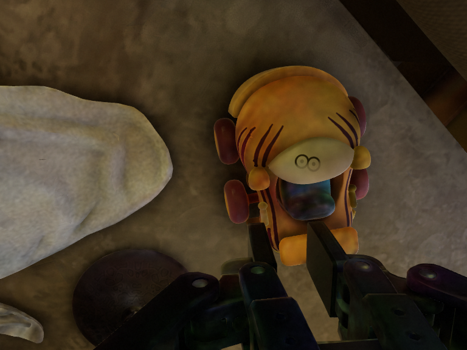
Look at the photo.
Robot self-check: advance 0.03 m in gripper direction; still short of the orange toy at column 303, row 124?
yep
Can you confirm the jaws are lined up with the orange toy at column 303, row 124 to within 0.03 m?
nope
what move, relative to the hand itself, reaches point column 286, row 178
In m, please.
right: 0.010 m; up: 0.012 m; forward: 0.056 m
I need to point straight at point column 133, row 273. How much left/right, how much up/down in m?
left: 0.088 m; down: 0.072 m
Approach-axis distance from fingertips to point column 133, row 273, please. In m, please.
roughly 0.105 m
Robot, is point column 276, row 123 under 0.2 m from your finger tips?
yep
